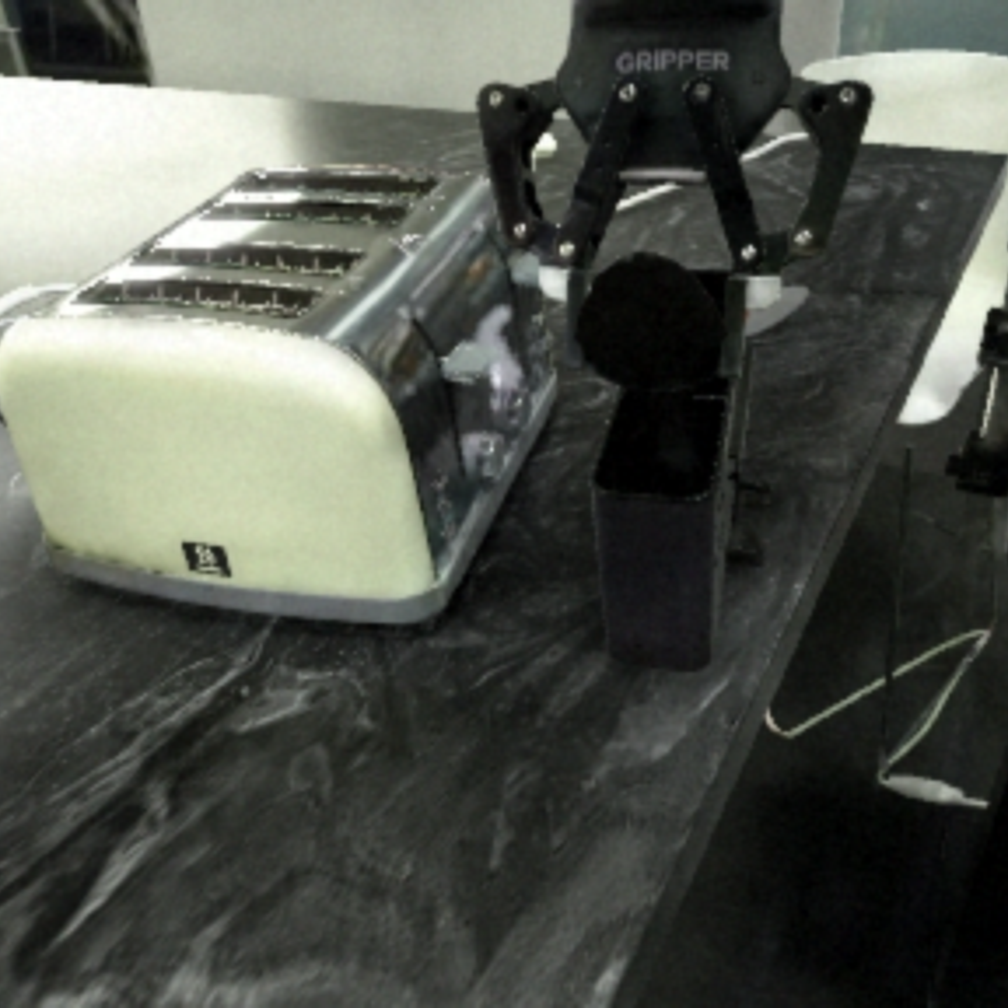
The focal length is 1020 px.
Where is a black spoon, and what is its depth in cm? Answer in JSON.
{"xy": [656, 323], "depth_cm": 36.0}
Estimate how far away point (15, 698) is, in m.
0.55
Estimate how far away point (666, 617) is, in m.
0.51
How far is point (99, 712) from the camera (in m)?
0.53
